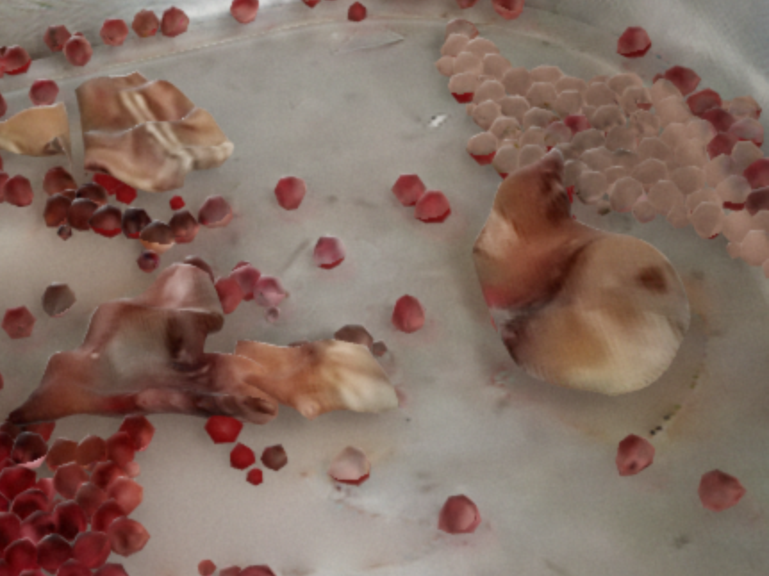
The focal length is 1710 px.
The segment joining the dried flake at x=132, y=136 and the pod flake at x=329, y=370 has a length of 0.056 meters.
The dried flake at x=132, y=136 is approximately 0.020 meters in width.
